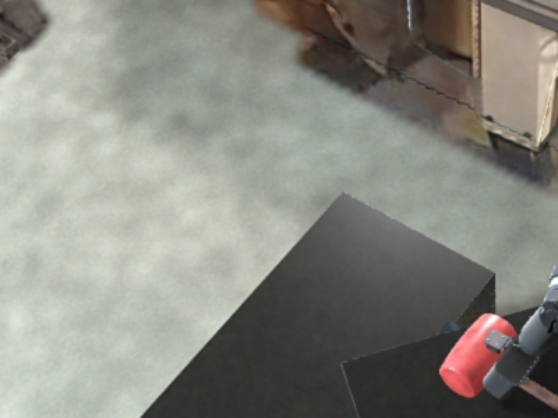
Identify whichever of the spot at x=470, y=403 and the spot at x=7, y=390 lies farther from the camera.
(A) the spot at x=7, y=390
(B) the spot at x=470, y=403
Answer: (A)
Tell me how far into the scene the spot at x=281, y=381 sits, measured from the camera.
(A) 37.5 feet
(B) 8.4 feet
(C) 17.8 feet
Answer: (B)
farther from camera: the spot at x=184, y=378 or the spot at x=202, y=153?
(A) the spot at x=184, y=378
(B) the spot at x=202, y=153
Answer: (B)
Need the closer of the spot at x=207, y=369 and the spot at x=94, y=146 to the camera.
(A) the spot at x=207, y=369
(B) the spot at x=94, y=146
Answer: (A)
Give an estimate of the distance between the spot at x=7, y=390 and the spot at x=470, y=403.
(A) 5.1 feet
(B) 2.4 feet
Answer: (A)
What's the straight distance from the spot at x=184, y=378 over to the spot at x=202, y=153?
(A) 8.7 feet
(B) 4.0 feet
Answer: (B)
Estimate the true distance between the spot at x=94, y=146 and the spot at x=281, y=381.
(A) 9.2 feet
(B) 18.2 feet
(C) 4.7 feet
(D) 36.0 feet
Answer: (C)
